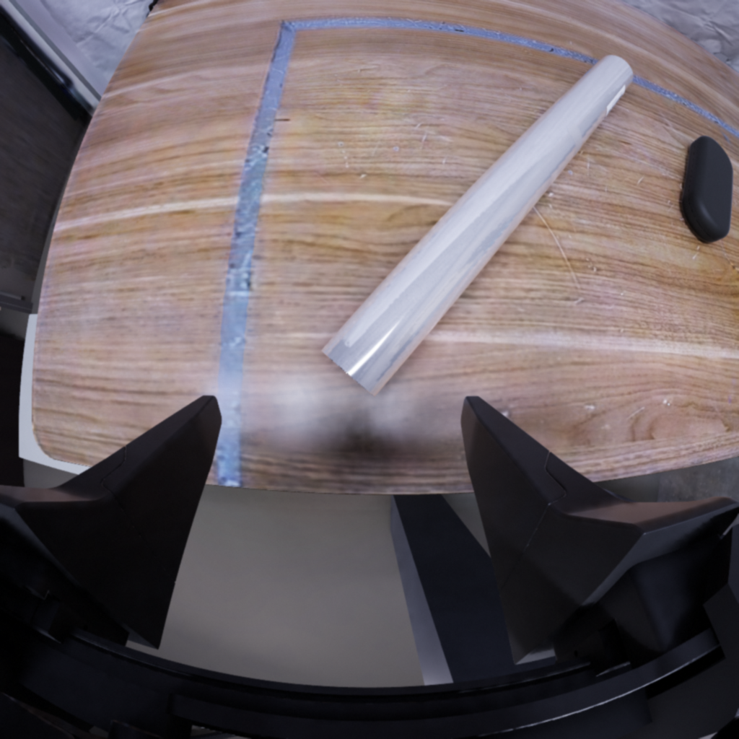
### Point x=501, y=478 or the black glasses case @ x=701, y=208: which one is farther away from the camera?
the black glasses case @ x=701, y=208

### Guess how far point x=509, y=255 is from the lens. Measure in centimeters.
26.3cm

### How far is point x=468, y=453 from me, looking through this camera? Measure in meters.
0.102m

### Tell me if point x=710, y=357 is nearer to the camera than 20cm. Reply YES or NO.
NO

